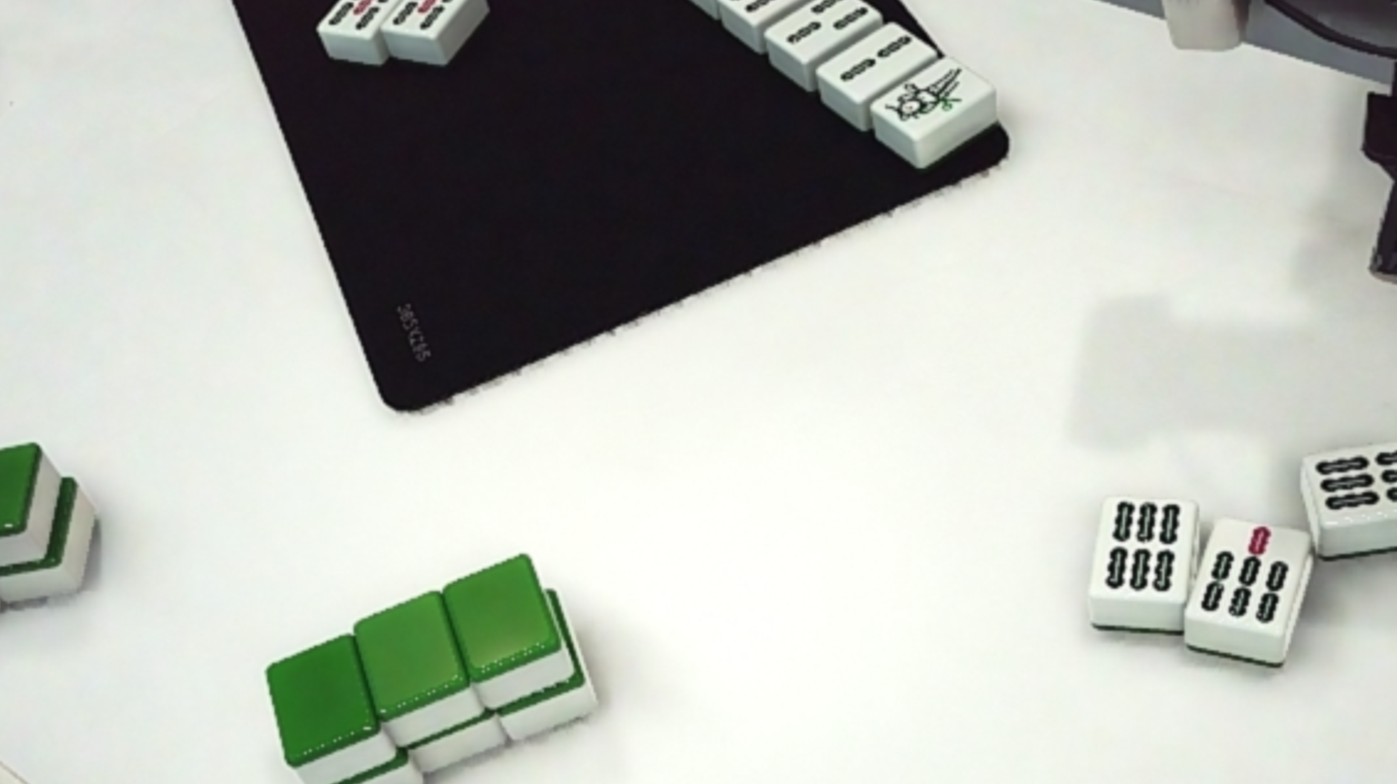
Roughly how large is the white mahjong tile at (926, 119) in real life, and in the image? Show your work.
Actual size ≈ 5.1 cm
Opposite edges: (883, 148), (986, 81)
Size in pixels = √((986 - 883)² + (148 - 81)²) = 123 px
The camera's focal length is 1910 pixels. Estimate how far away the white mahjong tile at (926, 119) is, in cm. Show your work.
Distance = focal length · actual size / size in pixels = 1910 · 5.1 / 123 = 79.2 cm
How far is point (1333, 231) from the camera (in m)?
0.750
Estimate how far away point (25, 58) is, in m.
0.998
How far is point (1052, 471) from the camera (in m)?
0.705
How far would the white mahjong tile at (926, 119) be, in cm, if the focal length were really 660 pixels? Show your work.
Distance = focal length · actual size / size in pixels = 660 · 5.1 / 123 = 27.4 cm
